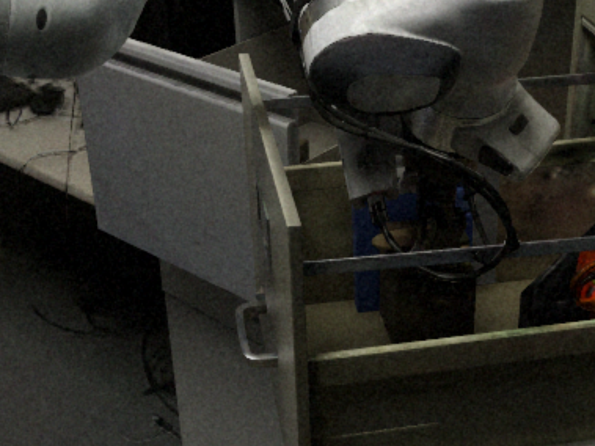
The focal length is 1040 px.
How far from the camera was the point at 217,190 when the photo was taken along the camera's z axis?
128.4 cm

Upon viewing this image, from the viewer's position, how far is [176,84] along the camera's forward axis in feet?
4.155

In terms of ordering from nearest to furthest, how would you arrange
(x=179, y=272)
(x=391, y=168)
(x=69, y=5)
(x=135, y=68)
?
1. (x=69, y=5)
2. (x=391, y=168)
3. (x=135, y=68)
4. (x=179, y=272)

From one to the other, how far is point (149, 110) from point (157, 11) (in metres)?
0.773

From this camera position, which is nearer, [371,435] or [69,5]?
[69,5]

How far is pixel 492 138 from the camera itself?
0.824 meters

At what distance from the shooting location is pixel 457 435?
852 mm

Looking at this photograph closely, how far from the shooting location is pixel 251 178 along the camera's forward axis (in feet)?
3.337

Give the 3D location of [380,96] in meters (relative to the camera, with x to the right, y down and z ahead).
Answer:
(0.061, -0.093, 0.760)

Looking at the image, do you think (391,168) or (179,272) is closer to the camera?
(391,168)

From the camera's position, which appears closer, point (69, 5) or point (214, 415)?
point (69, 5)

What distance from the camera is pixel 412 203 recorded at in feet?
3.541

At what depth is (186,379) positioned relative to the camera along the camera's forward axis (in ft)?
5.900

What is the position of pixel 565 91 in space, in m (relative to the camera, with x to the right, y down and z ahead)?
(0.436, -0.213, 1.670)

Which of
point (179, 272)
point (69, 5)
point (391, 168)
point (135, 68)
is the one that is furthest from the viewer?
point (179, 272)

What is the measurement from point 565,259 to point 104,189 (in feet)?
2.306

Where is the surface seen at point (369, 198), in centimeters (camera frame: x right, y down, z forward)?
(5.8, -2.0, 83.3)

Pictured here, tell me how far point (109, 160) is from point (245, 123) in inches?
17.60

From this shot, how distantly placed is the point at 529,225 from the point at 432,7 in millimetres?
476

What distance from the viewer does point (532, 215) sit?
1140 millimetres

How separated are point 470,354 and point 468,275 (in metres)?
0.066

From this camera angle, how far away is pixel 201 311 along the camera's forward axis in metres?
1.680

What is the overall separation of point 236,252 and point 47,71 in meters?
0.637
